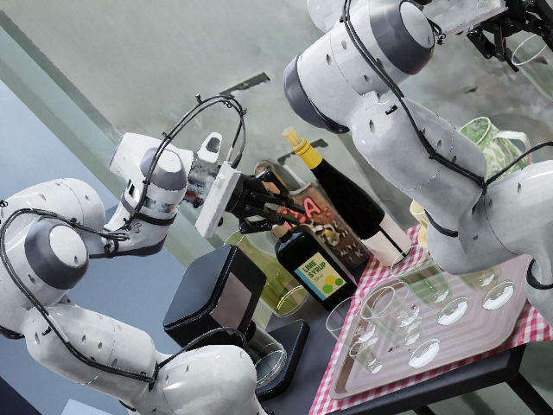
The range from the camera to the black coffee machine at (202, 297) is 2.96m.
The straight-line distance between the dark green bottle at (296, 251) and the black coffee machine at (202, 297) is 0.22m.
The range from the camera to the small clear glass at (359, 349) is 2.85m.
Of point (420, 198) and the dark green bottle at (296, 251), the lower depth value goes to point (420, 198).
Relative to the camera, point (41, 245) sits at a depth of 2.27m.
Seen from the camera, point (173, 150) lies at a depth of 2.74m.
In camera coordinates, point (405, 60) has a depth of 2.00m.
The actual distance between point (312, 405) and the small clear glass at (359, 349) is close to 0.16m.
